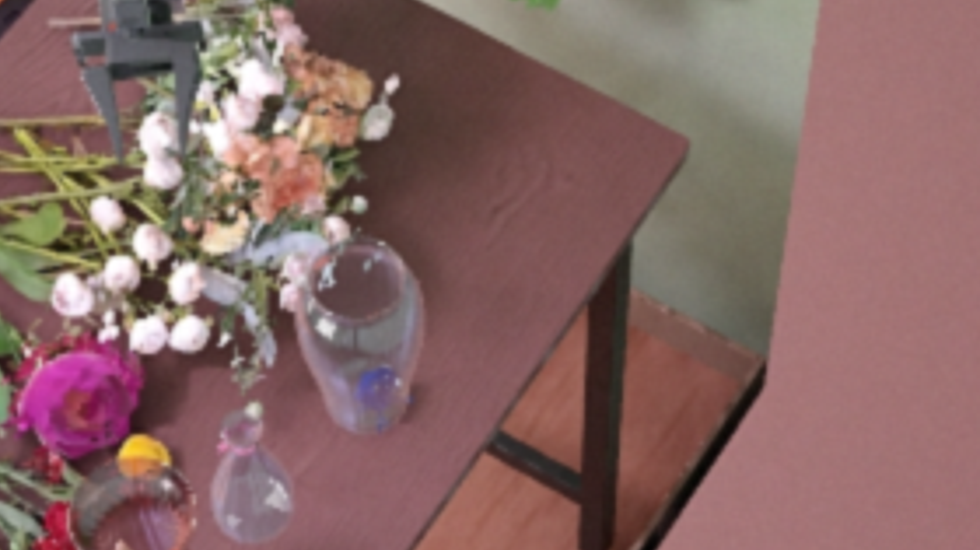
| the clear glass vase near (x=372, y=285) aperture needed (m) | 0.10 |
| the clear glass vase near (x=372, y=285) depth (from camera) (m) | 2.52 |
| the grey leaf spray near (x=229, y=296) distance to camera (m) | 2.55 |
